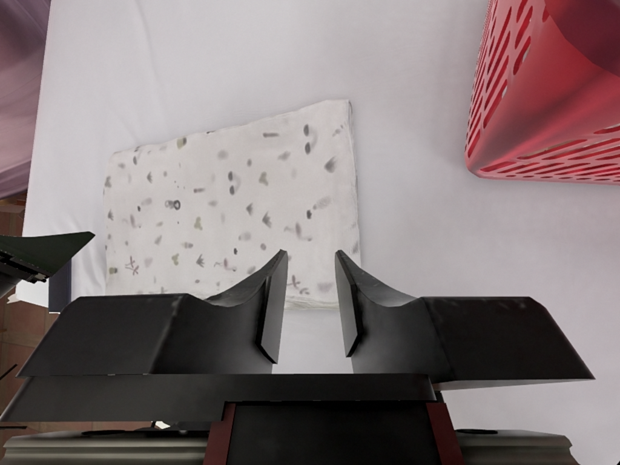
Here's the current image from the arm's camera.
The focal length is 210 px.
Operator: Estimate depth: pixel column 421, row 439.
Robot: 27 mm
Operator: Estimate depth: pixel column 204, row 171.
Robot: 354 mm
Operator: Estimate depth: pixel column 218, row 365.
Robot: 51 mm
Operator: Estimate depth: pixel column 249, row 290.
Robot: 85 mm
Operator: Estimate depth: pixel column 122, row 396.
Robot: 29 mm
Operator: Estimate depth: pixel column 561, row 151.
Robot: 137 mm
